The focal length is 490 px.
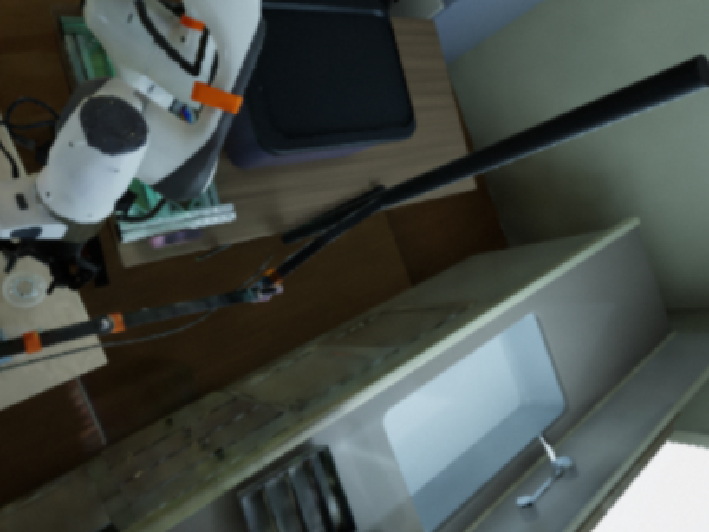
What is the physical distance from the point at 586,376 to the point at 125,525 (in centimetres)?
152.6

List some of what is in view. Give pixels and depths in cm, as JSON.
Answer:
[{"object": "grey caddy", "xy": [290, 520], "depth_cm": 111.0}, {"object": "kitchen furniture", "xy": [113, 454], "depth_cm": 153.9}]

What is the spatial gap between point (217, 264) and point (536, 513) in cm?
140.5

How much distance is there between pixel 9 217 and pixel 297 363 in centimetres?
143.0

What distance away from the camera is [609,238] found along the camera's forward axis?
1956 mm

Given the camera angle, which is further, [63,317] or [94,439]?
[94,439]

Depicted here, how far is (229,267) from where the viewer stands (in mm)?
2021

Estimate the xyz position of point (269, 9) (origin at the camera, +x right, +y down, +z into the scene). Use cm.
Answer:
(-18.9, -56.6, 108.7)

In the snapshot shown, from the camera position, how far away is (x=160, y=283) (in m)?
1.857

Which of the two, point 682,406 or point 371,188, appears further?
point 682,406

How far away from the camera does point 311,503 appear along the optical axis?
114.3 centimetres

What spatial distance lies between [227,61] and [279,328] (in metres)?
1.614

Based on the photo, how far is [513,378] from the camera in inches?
72.19

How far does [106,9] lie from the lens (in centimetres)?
73.7

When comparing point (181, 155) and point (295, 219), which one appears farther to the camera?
point (295, 219)

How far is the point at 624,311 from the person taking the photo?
1.977 metres

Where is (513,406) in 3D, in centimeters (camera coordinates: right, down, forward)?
(57.2, 50.8, 181.8)

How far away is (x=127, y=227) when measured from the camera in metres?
1.063
